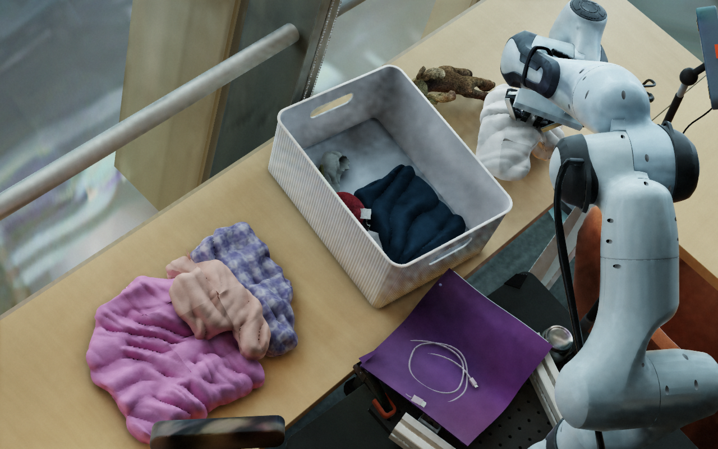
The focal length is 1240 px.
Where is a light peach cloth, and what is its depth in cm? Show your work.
Position in the image: (221, 298)
Opposite edges: (172, 261), (262, 357)
Size in pixels = √((262 − 172)² + (357 − 261)²) = 132 px
Physical size ≈ 23.3 cm
Depth = focal length × physical size / size in pixels = 1240 × 23.3 / 132 = 218.9 cm
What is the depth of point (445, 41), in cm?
265.6
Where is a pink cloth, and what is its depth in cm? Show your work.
Position in the image: (164, 361)
Opposite edges: (120, 294), (207, 415)
Size in pixels = √((207 − 120)² + (415 − 294)²) = 149 px
Physical size ≈ 25.7 cm
Depth = focal length × physical size / size in pixels = 1240 × 25.7 / 149 = 213.9 cm
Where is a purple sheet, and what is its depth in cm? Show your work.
Position in the image: (463, 318)
Opposite edges: (406, 318), (513, 398)
Size in pixels = √((513 − 406)² + (398 − 318)²) = 134 px
Physical size ≈ 23.4 cm
Depth = focal length × physical size / size in pixels = 1240 × 23.4 / 134 = 216.5 cm
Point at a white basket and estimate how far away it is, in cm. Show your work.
Position in the image: (376, 119)
Opposite edges: (319, 93), (453, 267)
Size in pixels = √((453 − 319)² + (267 − 93)²) = 220 px
Physical size ≈ 40.9 cm
Depth = focal length × physical size / size in pixels = 1240 × 40.9 / 220 = 230.5 cm
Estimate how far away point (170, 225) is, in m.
2.239
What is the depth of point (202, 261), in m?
2.159
